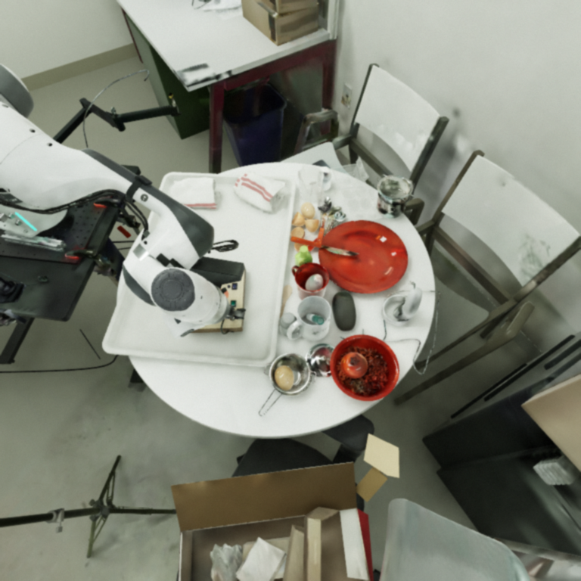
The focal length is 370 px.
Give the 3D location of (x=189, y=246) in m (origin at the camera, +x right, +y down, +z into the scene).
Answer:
(-0.179, -0.078, 0.646)

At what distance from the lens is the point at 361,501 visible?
39.40 inches

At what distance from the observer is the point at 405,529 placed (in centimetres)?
73.6

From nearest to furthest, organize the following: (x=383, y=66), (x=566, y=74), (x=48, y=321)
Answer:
(x=566, y=74) < (x=383, y=66) < (x=48, y=321)

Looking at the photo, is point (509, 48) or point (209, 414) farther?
point (509, 48)

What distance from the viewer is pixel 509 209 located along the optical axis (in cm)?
122.8

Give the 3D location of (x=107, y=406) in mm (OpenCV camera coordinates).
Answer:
(-811, 513, 1615)

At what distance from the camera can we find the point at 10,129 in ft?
1.761

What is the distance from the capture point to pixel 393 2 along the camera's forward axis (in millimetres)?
1415

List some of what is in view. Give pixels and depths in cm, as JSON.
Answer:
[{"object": "striped white towel", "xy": [267, 190], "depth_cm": 113.8}, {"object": "silver cylindrical container", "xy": [390, 191], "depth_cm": 114.6}, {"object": "white printed mug", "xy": [325, 312], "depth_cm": 95.3}, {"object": "red plate", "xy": [377, 269], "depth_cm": 105.3}, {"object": "chair", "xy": [404, 132], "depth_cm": 152.5}]

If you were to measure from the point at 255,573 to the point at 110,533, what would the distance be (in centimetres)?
85.9

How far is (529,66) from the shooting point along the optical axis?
1.100 metres

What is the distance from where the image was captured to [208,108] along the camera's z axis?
7.930 ft

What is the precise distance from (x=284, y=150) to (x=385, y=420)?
5.779 feet

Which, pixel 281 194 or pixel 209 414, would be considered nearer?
pixel 209 414

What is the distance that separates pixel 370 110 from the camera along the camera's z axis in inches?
64.02

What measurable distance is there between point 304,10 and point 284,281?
1354 mm

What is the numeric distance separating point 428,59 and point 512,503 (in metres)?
1.520
